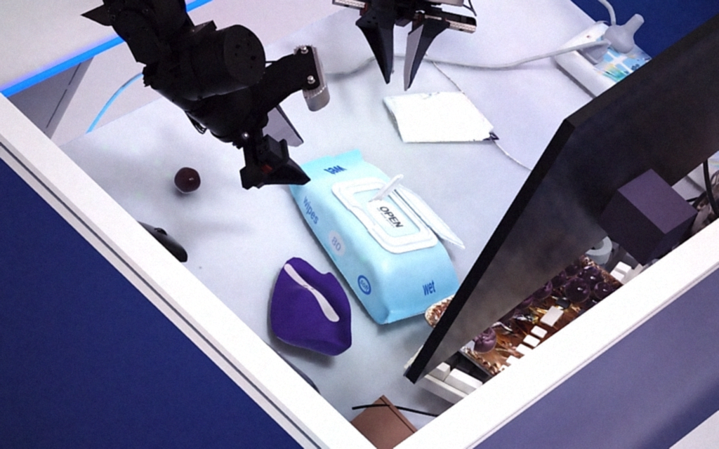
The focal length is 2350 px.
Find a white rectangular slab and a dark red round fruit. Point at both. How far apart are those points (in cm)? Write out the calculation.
White rectangular slab: pixel (452, 121), depth ≈ 274.4 cm
Dark red round fruit: pixel (188, 184), depth ≈ 250.6 cm
Offset in the image plane ≈ 30.0 cm
Depth offset = 274.4 - 250.6 = 23.8 cm
Straight-line distance = √(offset in the image plane² + depth offset²) = √(30.0² + 23.8²) = 38.3 cm
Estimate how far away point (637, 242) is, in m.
2.316
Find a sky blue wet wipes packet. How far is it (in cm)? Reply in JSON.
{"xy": [383, 259], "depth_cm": 247.4}
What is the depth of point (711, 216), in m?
2.667
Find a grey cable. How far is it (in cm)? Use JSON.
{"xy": [523, 60], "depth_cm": 285.3}
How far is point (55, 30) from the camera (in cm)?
263.4
